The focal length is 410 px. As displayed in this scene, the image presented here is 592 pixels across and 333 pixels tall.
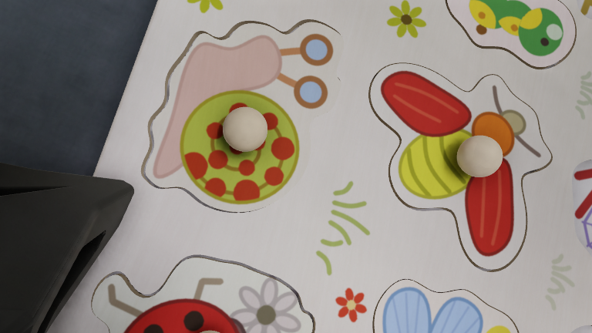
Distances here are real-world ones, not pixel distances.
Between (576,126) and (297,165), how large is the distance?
0.313ft

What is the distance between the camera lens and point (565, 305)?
12.8 centimetres

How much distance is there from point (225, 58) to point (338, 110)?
38 millimetres

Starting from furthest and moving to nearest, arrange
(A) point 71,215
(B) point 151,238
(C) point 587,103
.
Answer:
(C) point 587,103, (B) point 151,238, (A) point 71,215

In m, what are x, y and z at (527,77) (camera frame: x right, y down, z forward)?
(0.078, -0.030, 0.138)

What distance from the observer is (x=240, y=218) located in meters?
0.120

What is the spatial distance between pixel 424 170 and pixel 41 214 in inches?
4.07

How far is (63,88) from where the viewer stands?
12.6cm

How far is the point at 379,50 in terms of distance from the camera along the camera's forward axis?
13.3 cm

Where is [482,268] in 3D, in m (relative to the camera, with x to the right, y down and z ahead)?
(0.059, 0.032, 0.130)

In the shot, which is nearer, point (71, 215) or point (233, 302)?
point (71, 215)

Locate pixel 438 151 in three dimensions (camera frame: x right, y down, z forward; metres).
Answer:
(0.045, -0.005, 0.130)

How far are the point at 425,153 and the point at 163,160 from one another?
3.15 inches

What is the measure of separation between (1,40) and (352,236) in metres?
0.123

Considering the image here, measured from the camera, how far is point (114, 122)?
0.393 ft

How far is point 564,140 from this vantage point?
0.136m

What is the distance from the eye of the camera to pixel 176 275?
0.379ft

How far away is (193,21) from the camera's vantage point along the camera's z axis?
0.417 ft

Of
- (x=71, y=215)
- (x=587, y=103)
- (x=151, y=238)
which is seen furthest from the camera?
(x=587, y=103)

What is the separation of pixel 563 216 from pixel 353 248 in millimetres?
70

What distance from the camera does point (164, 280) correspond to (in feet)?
0.377

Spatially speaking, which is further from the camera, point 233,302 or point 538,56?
point 538,56
